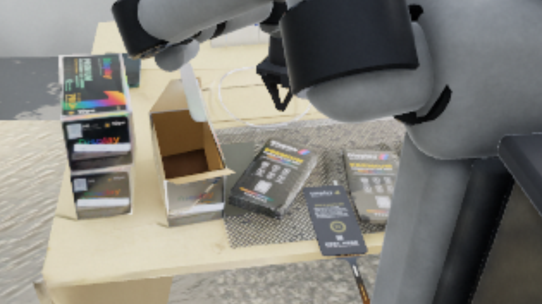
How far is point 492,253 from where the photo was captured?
1.560 feet

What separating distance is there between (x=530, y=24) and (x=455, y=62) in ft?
0.176

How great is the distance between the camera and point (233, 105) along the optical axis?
124.9 centimetres

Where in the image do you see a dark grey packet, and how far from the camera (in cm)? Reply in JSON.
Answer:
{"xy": [272, 191], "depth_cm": 99.7}

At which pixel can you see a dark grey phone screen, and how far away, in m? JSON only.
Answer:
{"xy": [353, 261], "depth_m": 0.917}

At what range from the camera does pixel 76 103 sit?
86.9cm

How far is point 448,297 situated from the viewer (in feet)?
1.800

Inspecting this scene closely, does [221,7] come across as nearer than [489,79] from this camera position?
No

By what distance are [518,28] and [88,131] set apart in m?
0.621

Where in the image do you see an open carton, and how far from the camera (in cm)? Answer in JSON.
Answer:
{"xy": [197, 157], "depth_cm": 110.6}

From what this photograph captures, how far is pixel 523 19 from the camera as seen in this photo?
0.425m

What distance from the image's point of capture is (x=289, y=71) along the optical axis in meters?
0.451

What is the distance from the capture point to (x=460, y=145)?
0.473 m

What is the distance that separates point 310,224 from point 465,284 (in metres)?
0.453

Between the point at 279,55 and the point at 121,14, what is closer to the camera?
the point at 121,14

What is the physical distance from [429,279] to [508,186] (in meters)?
0.129

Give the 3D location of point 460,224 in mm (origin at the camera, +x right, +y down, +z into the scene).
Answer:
(153, 58, 507)

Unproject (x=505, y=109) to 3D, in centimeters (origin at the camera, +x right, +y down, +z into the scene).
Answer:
(17.0, -3.2, 45.7)

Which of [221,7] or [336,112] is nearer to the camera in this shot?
[336,112]

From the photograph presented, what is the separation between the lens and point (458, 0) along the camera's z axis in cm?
43.6
